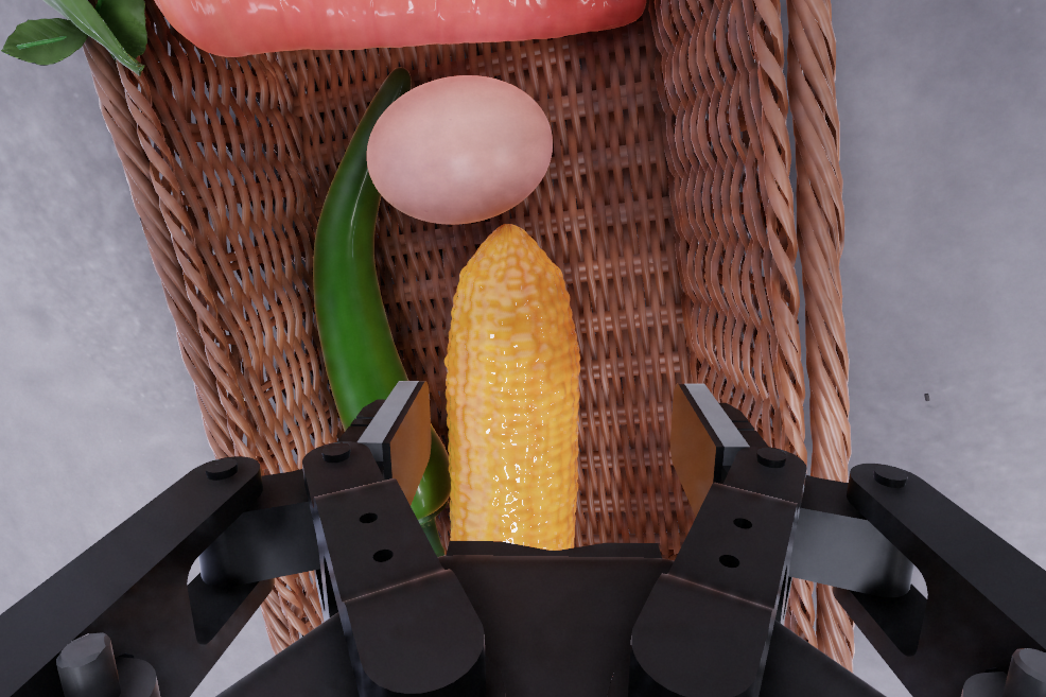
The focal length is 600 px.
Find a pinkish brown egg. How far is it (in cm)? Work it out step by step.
Position in the image: (441, 124)
Edges: (367, 150), (552, 150)
Apparent span = 552 - 367 = 185 px
Real span: about 5.5 cm
Depth = focal length * real span / apparent span = 600 * 5.5 / 185 = 17.8 cm
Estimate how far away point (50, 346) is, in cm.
28.5
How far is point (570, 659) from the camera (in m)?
0.067
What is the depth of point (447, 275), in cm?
21.9
